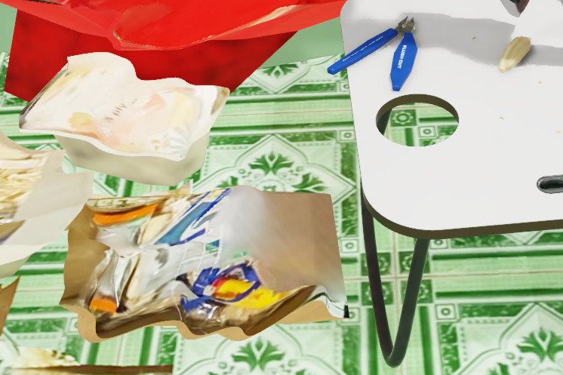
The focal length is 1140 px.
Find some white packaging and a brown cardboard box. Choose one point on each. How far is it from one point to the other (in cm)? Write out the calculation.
White packaging: pixel (149, 149), depth ≈ 197.2 cm
Brown cardboard box: pixel (211, 275), depth ≈ 179.2 cm
Difference in the image plane ≈ 21.5 cm
Depth difference = 197.2 - 179.2 = 18.0 cm
Straight-line distance = √(difference in the image plane² + depth difference²) = √(21.5² + 18.0²) = 28.0 cm
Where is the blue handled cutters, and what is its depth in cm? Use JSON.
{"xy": [408, 43], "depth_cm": 172.1}
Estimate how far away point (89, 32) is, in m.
2.086
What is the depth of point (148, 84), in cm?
212.6
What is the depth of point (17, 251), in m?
1.772
